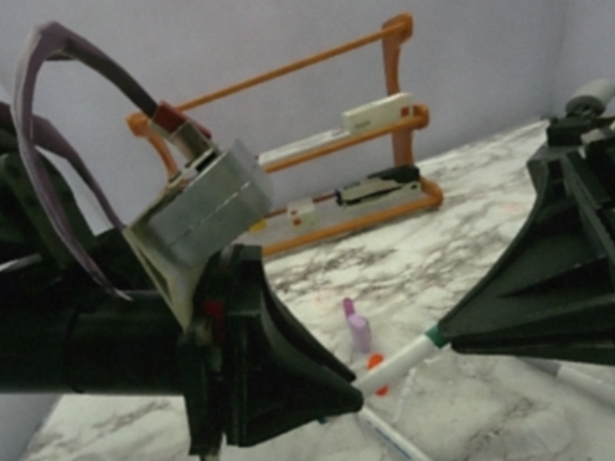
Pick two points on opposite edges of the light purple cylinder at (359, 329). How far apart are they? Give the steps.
Actual size ≈ 4.7 cm
Opposite edges: (355, 314), (365, 353)
Size in the image = √((365 − 355)² + (353 − 314)²) = 40 px
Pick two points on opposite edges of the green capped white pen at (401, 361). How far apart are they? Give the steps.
Actual size ≈ 5.5 cm
Opposite edges: (359, 390), (431, 341)
Size in the image = √((431 − 359)² + (390 − 341)²) = 87 px
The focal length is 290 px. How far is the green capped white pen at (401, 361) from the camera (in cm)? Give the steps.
Depth = focal length × actual size / size in the image = 290 × 5.5 / 87 = 18.3 cm
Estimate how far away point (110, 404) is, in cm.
37.7
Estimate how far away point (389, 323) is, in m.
0.349
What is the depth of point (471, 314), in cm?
16.3
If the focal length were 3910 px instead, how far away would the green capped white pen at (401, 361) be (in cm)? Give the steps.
Depth = focal length × actual size / size in the image = 3910 × 5.5 / 87 = 247.2 cm
